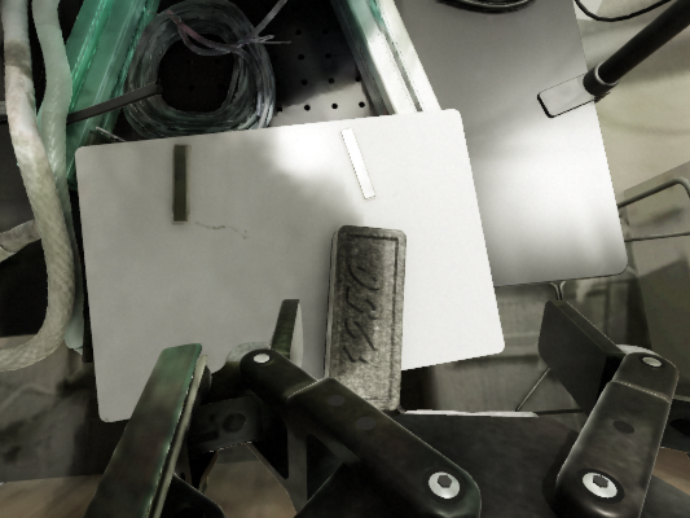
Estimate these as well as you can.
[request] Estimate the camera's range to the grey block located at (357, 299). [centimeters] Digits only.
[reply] 31.0
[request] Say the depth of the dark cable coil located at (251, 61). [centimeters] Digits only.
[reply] 37.3
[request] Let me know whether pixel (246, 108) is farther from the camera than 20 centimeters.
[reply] Yep.
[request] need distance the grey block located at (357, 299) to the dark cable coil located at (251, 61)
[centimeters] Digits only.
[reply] 22.3
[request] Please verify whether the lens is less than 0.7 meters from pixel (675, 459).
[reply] Nope.
